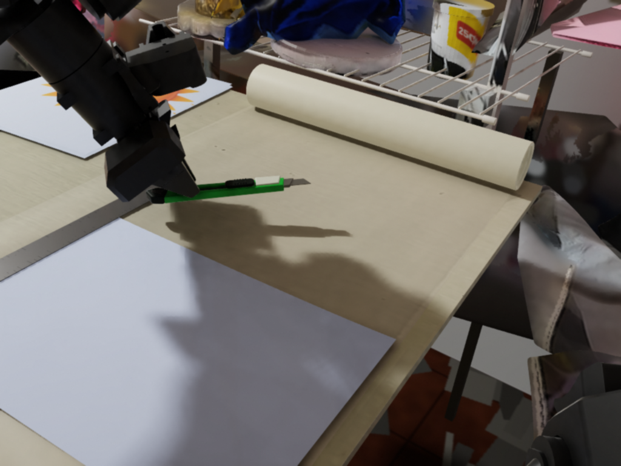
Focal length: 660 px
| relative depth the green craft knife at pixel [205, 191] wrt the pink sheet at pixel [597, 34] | -203 millimeters |
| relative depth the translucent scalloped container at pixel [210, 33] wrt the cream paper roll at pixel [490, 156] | 233 millimeters |
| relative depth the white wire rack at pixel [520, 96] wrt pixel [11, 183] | 194 millimeters |
